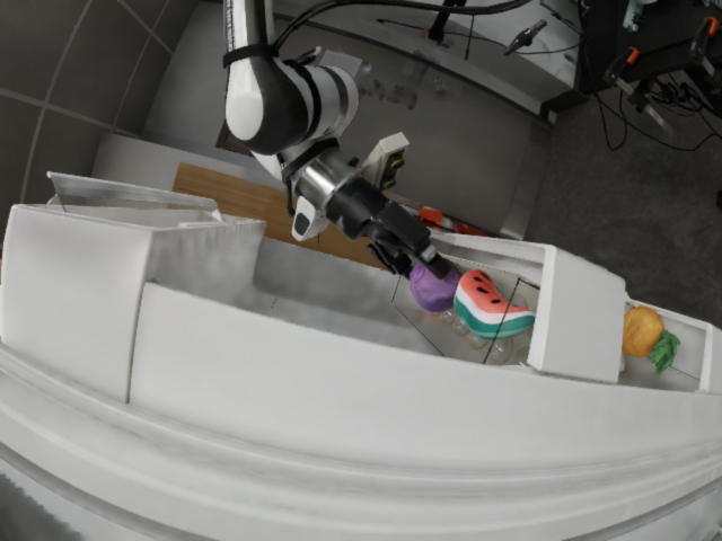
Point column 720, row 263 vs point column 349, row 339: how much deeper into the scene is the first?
64.8 cm behind.
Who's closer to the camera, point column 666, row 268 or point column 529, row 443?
Point column 529, row 443 sits closer.
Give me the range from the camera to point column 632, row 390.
Approximately 21.3 cm.
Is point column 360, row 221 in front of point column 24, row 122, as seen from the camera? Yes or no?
yes
